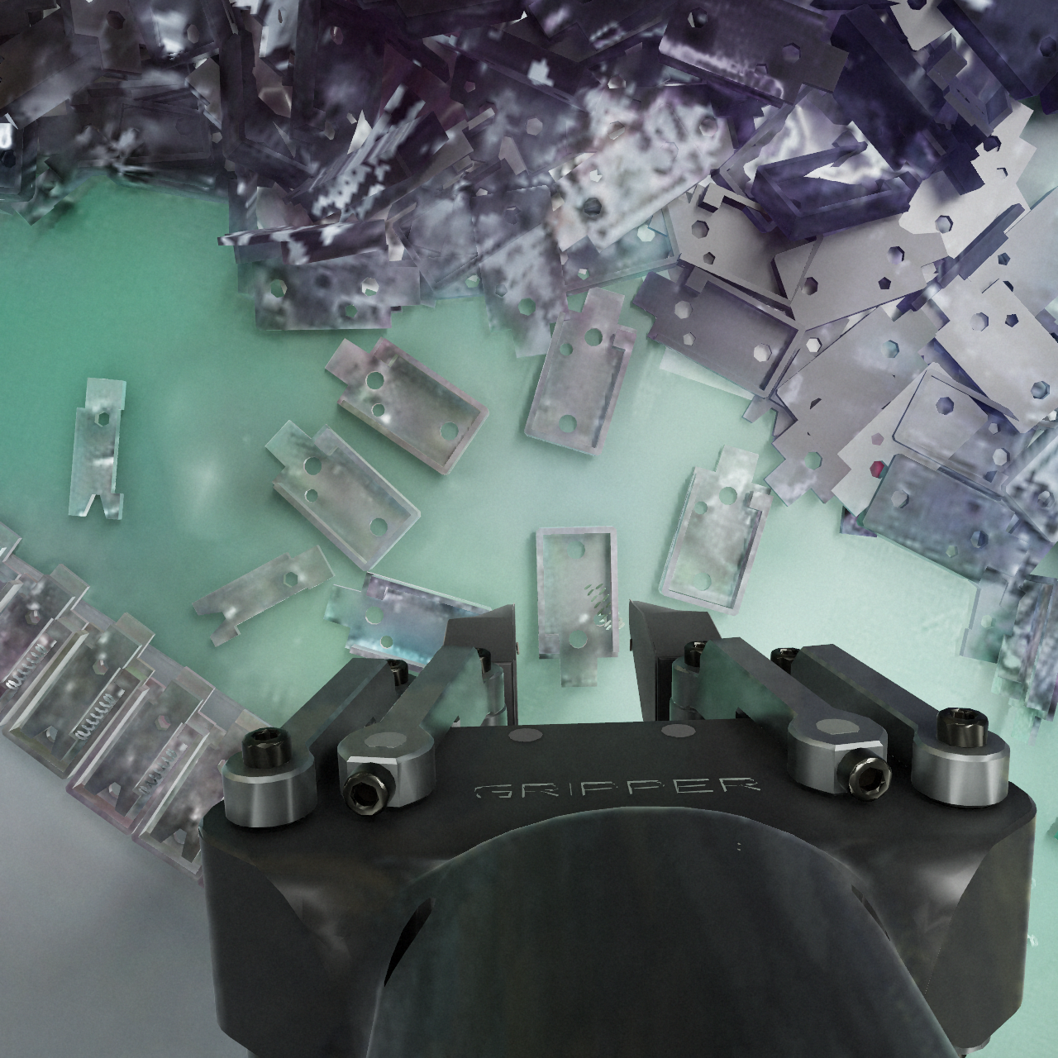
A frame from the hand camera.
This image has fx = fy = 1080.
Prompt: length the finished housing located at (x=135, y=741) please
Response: 3.8 centimetres.

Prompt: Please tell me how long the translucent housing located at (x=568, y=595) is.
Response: 3.8 centimetres.

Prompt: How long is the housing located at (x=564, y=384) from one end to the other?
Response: 3.9 centimetres.

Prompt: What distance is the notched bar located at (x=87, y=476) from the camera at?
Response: 24.9 centimetres.

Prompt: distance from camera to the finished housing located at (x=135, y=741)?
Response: 24.6 centimetres.

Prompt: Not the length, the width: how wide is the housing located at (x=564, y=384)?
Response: 1.8 centimetres.

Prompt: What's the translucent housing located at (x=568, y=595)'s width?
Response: 1.8 centimetres.

